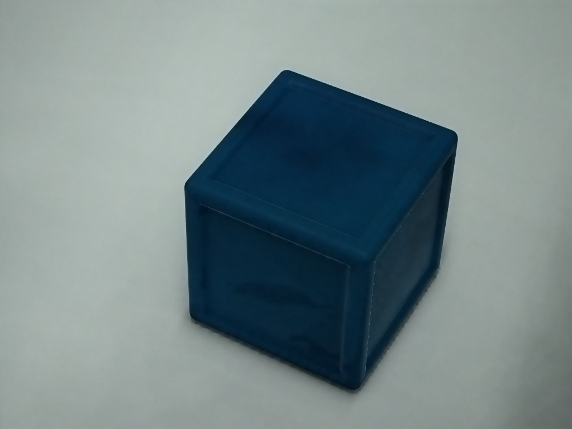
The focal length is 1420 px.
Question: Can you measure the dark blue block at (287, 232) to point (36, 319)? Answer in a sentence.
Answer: It comes to 3.5 inches.

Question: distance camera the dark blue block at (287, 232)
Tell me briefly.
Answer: Roughly 14.0 inches from the viewpoint.

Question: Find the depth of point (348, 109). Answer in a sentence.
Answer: Point (348, 109) sits about 15.2 inches away.

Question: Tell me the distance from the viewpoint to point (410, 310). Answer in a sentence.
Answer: I'd say 15.9 inches.

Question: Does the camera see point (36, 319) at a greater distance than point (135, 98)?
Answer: no

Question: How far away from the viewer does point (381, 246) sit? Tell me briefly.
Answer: Approximately 13.9 inches.

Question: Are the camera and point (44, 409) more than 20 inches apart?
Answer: no

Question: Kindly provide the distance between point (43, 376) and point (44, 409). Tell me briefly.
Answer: Looks like 0.4 inches.

